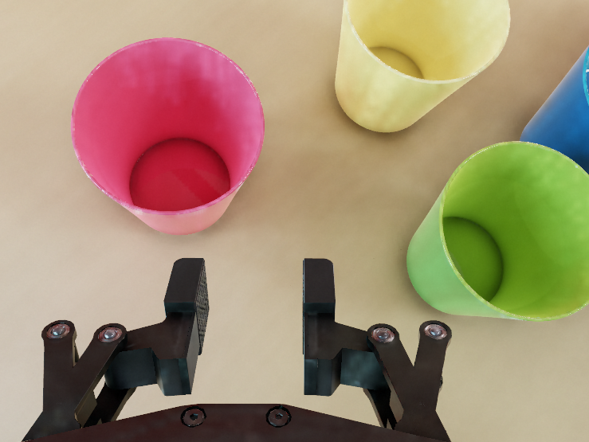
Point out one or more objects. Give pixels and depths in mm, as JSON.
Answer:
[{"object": "green plastic cup", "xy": [504, 263], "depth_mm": 328}, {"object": "pinkish-red plastic cup", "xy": [201, 146], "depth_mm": 326}]

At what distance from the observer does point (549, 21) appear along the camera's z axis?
376mm

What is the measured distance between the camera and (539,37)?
373 mm

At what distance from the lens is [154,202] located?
0.316m

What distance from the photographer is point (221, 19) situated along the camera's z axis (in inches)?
13.77

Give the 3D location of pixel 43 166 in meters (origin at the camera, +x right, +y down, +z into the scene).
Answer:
(-0.128, -0.028, 0.316)

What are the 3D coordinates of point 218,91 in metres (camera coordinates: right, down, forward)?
(-0.034, -0.057, 0.277)

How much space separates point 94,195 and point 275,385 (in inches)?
5.17

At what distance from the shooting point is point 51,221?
0.310 metres

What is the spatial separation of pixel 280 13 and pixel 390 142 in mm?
97

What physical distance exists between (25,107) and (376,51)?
192 millimetres

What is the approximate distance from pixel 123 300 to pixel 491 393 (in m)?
0.189

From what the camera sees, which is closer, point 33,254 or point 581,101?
point 581,101

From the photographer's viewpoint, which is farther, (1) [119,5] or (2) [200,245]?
(1) [119,5]

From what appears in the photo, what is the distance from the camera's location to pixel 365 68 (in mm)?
277

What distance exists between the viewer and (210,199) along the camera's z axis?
0.320 metres

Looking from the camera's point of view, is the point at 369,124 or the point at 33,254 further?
the point at 369,124

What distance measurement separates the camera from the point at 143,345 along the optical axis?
0.142m
